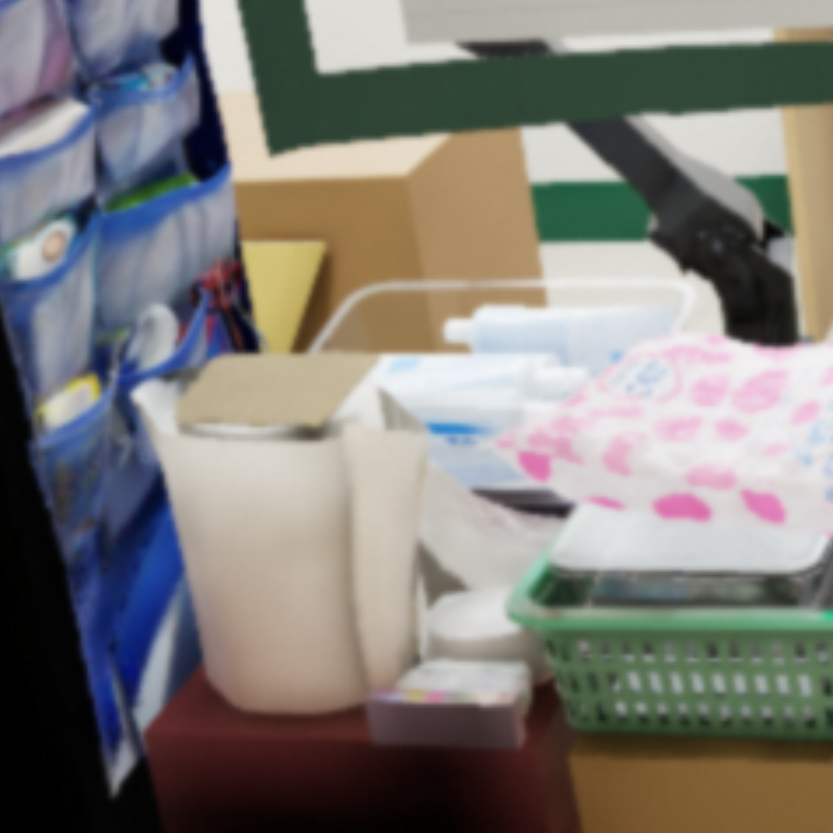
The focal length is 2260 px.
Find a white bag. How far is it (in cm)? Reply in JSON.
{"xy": [299, 638], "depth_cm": 127.8}
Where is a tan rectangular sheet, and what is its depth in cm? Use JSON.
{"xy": [260, 404], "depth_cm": 127.8}
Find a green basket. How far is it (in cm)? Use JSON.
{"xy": [523, 600], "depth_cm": 123.0}
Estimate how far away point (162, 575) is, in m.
1.38
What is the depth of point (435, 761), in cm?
126.2
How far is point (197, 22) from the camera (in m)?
1.41
